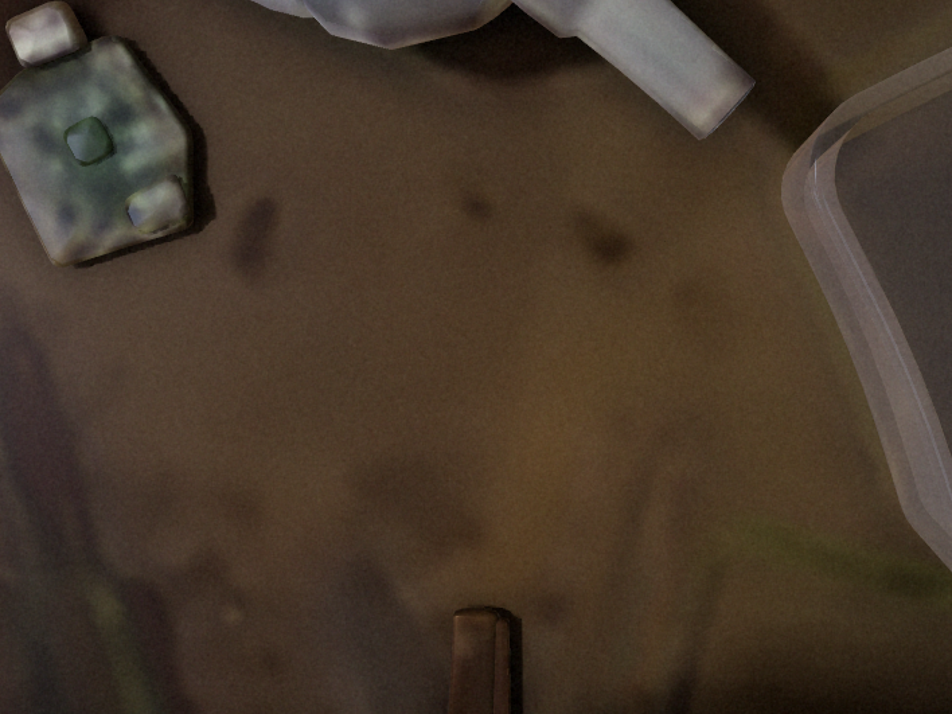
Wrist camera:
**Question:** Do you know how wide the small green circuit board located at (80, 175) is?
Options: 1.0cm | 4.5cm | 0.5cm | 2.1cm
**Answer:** 2.1cm

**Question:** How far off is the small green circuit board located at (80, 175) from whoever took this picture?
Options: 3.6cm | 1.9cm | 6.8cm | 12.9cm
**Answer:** 12.9cm

